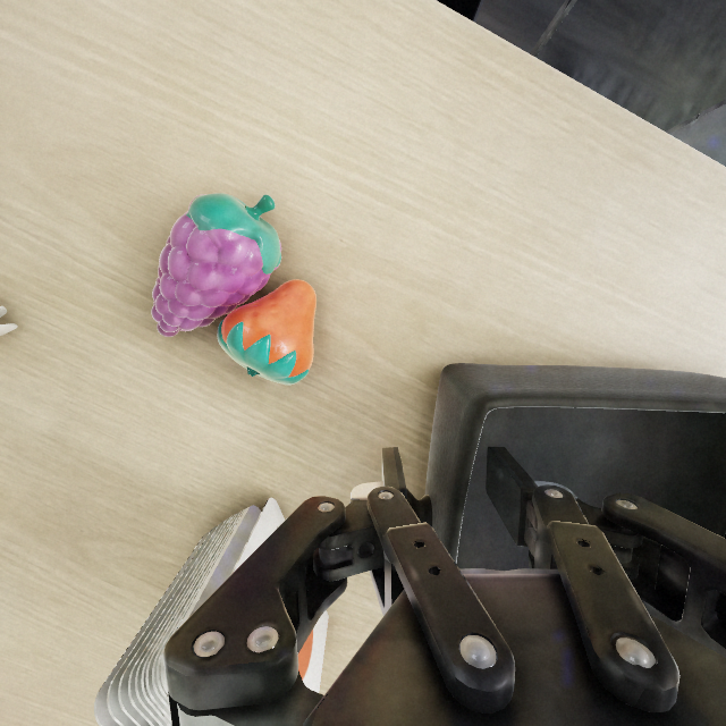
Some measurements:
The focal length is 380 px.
**For a 21 mm opening, is the red strawberry toy at (281, 324) narrow enough?
A: No
B: Yes**
A: No

**Where along the depth axis is the red strawberry toy at (281, 324), counting from the camera?
A: 162 mm
B: 107 mm
C: 46 mm
D: 70 mm**
A: 162 mm

**Does the purple grape toy at (225, 255) measure less than 100 mm from side to side?
A: Yes
B: No**
A: Yes

**Say the depth of the purple grape toy at (225, 255).
A: 271 mm
B: 84 mm
C: 488 mm
D: 151 mm**
D: 151 mm

